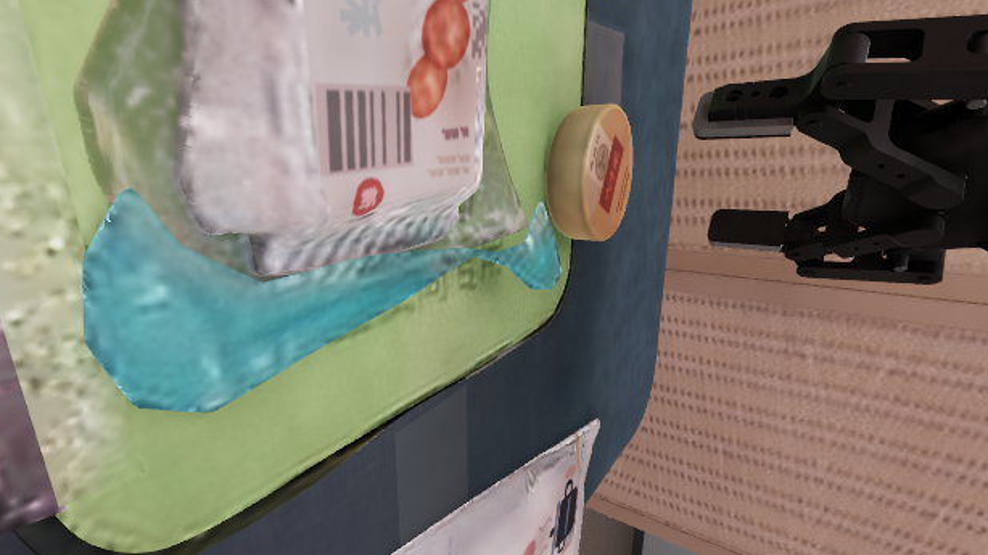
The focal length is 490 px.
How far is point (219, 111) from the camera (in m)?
0.119
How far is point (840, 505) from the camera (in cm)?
71.1
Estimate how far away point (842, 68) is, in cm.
17.0
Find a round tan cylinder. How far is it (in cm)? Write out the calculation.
Pixel: (605, 137)
Edges: (588, 106), (588, 239)
Apparent span = 239 - 106 = 133 px
Real span ~ 7.3 cm
Distance = focal length * real span / apparent span = 490 * 7.3 / 133 = 26.9 cm
